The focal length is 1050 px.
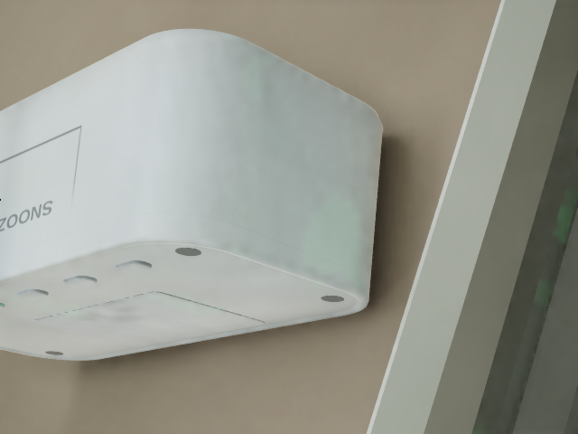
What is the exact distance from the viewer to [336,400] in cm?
24.8

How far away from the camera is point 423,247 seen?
24.3cm

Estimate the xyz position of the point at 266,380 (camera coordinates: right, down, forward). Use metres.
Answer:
(-0.006, 0.042, 0.268)

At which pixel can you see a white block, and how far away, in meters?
(103,167), 0.221 meters

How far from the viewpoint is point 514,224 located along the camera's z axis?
4.445ft

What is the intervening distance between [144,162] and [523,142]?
122.4 cm

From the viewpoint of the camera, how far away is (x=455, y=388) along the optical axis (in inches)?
52.93

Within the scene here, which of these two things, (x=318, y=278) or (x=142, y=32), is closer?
(x=318, y=278)

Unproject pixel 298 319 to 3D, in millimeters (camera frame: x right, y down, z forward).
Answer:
(2, 26, 263)

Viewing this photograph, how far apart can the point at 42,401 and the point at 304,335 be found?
0.122 metres

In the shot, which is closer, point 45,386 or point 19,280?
point 19,280

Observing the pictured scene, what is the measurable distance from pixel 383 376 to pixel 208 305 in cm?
4.6

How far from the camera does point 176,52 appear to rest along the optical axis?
0.218 m

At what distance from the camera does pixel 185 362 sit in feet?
0.970

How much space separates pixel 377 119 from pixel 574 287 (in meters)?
0.184

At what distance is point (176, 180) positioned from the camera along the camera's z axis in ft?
0.686

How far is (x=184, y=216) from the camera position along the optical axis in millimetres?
207
